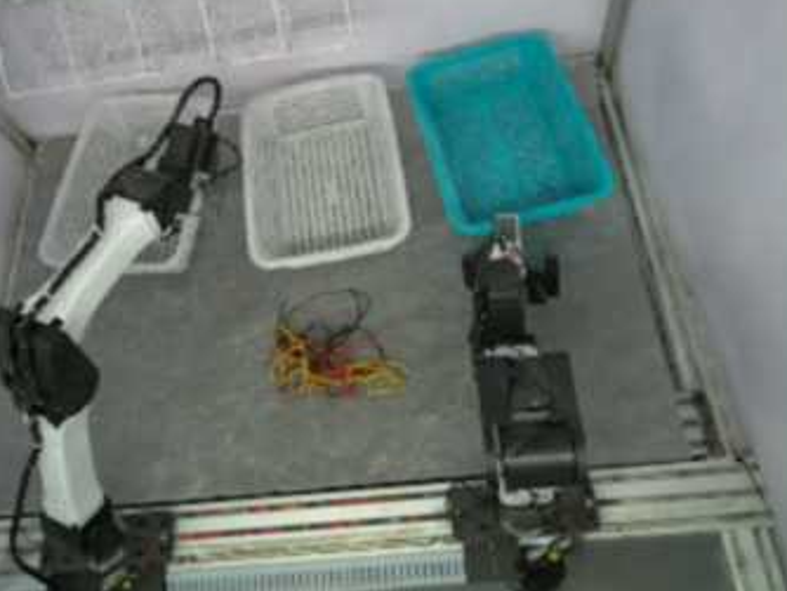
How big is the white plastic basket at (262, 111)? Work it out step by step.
Real size ≈ 26.7 cm
Opposite edges: (245, 185), (400, 157)
Size in the image = √((400 − 245)² + (185 − 157)²) = 158 px
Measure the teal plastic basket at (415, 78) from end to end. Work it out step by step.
Real size ≈ 26.5 cm
Opposite edges: (428, 158), (581, 109)
Size in the image = √((581 − 428)² + (158 − 109)²) = 161 px
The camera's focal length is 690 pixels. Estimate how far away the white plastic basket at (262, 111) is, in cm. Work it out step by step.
Distance from the camera = focal length × real size ÷ size in the image = 690 × 26.7 ÷ 158 = 116.6 cm
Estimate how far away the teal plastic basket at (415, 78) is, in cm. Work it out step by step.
Distance from the camera = focal length × real size ÷ size in the image = 690 × 26.5 ÷ 161 = 113.6 cm
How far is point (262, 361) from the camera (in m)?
1.137
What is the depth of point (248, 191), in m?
1.170
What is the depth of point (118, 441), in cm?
111.2
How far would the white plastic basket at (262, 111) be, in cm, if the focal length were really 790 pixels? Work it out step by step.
Distance from the camera = focal length × real size ÷ size in the image = 790 × 26.7 ÷ 158 = 133.5 cm
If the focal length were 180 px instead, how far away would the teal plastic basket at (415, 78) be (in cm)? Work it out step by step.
Distance from the camera = focal length × real size ÷ size in the image = 180 × 26.5 ÷ 161 = 29.6 cm
